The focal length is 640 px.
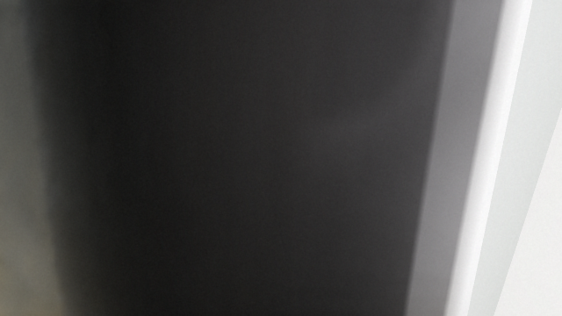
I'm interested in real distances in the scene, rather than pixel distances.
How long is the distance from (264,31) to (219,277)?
2.2 centimetres

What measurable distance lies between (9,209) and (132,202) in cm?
2.3

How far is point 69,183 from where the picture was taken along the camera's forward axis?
5.7 centimetres

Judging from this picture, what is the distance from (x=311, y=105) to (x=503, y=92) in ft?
0.10

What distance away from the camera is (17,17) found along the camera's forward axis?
53 millimetres

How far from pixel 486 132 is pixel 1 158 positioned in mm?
50

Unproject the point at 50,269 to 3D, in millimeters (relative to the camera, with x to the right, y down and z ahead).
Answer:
(-23, 11, 65)

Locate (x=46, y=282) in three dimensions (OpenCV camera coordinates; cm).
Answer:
(-2.5, 1.3, 6.7)

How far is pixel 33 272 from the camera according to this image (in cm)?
6.9

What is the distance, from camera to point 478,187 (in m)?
0.07

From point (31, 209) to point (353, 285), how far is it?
0.03 meters

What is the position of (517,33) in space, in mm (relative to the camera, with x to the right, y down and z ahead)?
(25, -13, 67)

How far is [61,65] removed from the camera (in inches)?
2.05

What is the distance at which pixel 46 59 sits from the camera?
5.3 cm

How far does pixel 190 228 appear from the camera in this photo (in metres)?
0.05

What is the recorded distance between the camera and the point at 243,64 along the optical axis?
0.05 metres

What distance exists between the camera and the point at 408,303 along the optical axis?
0.07 metres

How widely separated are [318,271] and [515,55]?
1.30 inches
